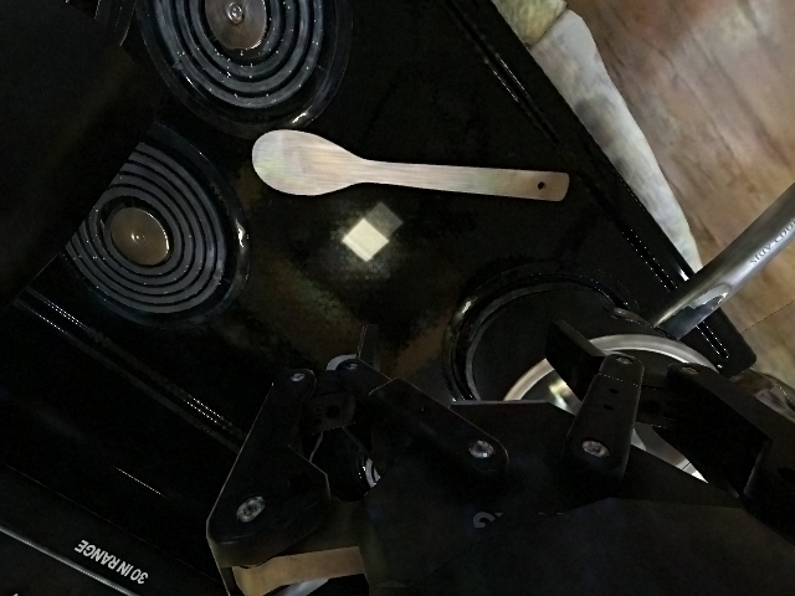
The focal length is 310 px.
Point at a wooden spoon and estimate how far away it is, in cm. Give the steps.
Position in the image: (318, 171)
Opposite edges: (252, 155), (525, 198)
Size in the image = √((525 − 252)² + (198 − 155)²) = 276 px
Actual size ≈ 26.7 cm
Distance from the camera = focal length × actual size ÷ size in the image = 310 × 26.7 ÷ 276 = 30.0 cm
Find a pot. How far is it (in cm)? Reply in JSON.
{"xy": [495, 378], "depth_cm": 27.3}
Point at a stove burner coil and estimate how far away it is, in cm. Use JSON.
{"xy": [144, 243], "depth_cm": 33.7}
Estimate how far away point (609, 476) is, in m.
0.066
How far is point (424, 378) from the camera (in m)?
0.392
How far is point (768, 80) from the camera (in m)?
0.985
